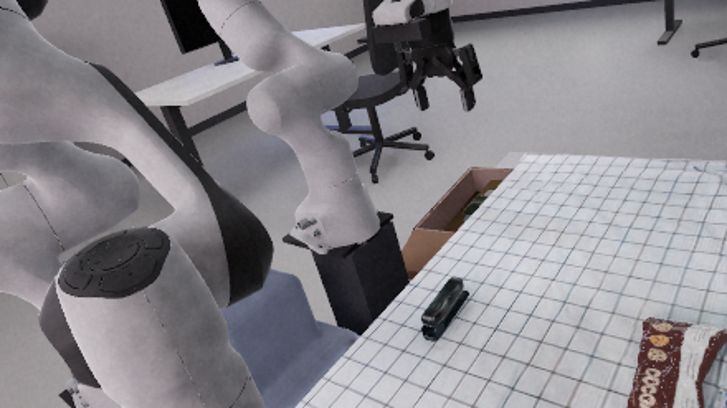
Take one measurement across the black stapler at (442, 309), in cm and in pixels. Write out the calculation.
Actual size: about 11.3 cm
Edge pixels: (423, 336), (463, 282)
Size in pixels = sqrt((463 - 423)^2 + (336 - 282)^2) = 67 px
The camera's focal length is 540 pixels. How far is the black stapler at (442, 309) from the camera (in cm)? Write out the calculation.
Depth = focal length * actual size / size in pixels = 540 * 11.3 / 67 = 91.1 cm
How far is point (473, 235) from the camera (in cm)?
110.4
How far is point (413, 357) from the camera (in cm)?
82.9
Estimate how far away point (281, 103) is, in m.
0.99
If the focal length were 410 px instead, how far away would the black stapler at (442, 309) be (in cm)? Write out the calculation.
Depth = focal length * actual size / size in pixels = 410 * 11.3 / 67 = 69.1 cm
